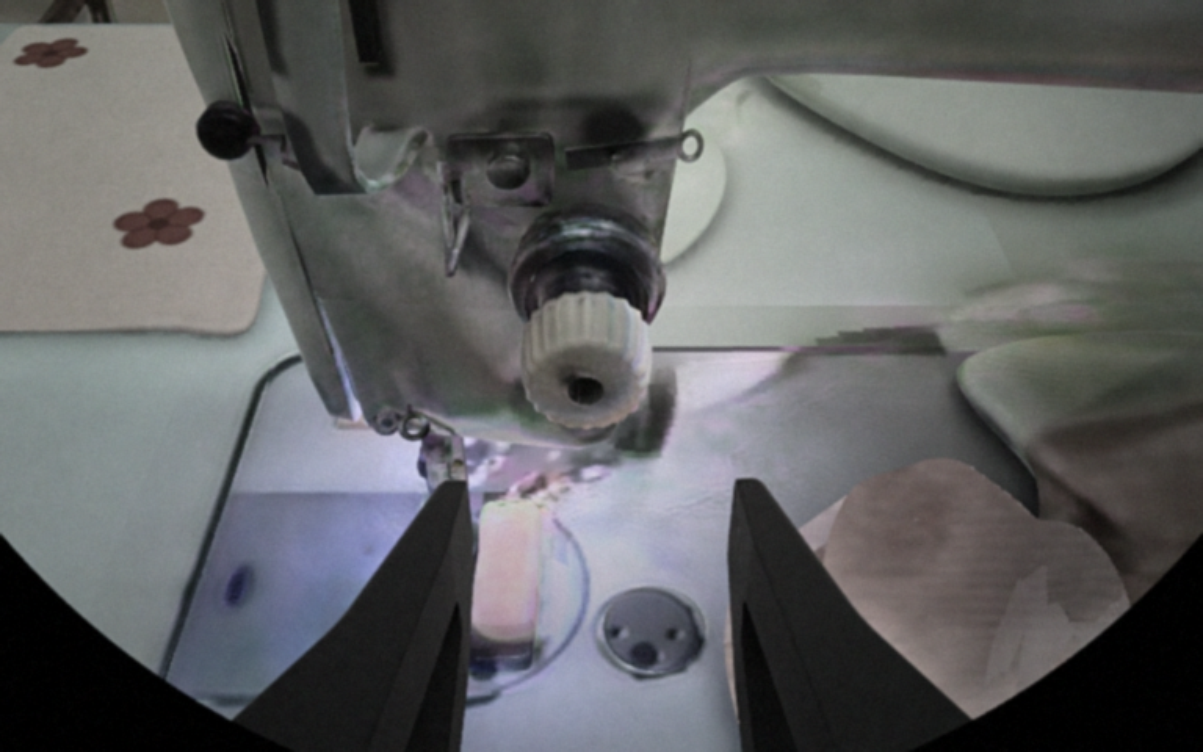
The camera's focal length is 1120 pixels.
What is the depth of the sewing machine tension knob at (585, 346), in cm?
16.2
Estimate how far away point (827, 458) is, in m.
0.313
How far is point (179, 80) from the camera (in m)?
0.481
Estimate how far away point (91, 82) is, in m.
0.481
